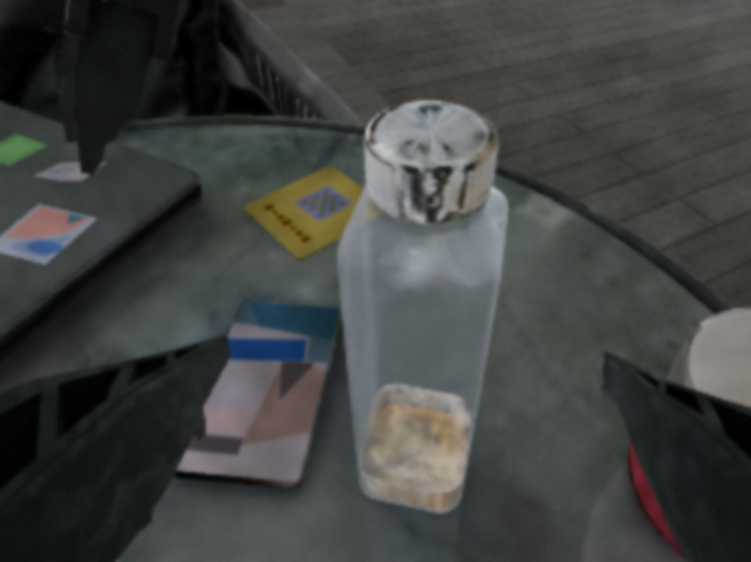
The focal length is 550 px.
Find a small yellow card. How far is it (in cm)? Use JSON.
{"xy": [316, 211], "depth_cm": 41.6}
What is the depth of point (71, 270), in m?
0.328
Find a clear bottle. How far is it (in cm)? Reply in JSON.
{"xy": [447, 307], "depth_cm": 15.8}
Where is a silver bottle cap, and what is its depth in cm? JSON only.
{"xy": [454, 160], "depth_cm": 14.0}
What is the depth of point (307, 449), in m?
0.269
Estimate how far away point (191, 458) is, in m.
0.264
